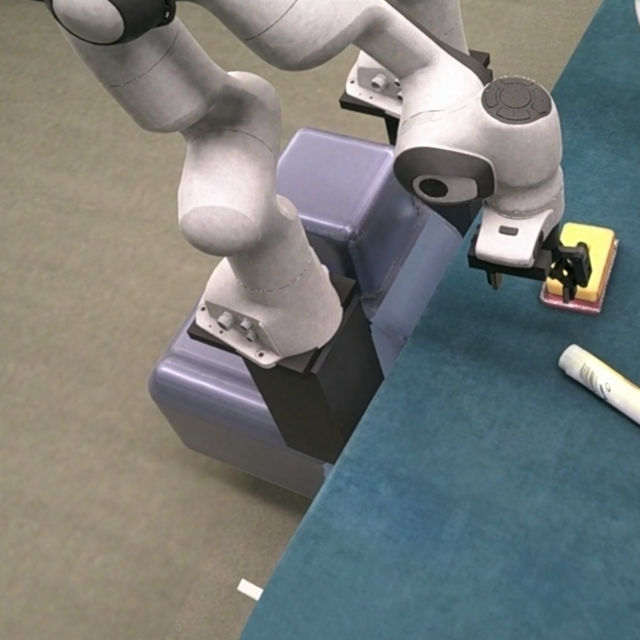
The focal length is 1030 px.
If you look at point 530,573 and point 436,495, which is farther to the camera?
point 436,495

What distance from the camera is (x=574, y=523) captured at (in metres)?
1.259

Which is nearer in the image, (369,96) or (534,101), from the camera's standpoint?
(534,101)

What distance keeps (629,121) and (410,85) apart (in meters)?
0.593

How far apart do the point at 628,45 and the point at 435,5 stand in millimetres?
377

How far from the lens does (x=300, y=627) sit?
4.127 ft

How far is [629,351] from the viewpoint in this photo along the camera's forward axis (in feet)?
4.514

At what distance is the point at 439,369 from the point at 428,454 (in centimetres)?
13.2

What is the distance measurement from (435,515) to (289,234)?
0.402 meters

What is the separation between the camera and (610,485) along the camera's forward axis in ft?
4.187

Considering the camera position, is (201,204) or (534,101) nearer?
(534,101)

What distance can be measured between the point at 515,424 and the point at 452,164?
426 mm

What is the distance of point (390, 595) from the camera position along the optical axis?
125.7 centimetres

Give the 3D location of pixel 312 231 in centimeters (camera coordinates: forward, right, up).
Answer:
(159.1, -1.2, 13.8)

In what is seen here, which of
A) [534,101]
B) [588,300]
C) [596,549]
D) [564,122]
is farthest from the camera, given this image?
[564,122]

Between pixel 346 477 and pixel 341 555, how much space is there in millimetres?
108

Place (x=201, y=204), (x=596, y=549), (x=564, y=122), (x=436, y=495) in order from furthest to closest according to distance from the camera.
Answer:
(x=564, y=122) → (x=436, y=495) → (x=596, y=549) → (x=201, y=204)

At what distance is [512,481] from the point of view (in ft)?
4.286

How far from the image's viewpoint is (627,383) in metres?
1.311

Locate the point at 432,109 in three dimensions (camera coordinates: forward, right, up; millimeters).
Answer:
(1103, 120, 227)

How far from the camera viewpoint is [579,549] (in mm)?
1240

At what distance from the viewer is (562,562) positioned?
1235mm

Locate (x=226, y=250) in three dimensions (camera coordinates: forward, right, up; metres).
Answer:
(1.180, -0.108, 0.080)
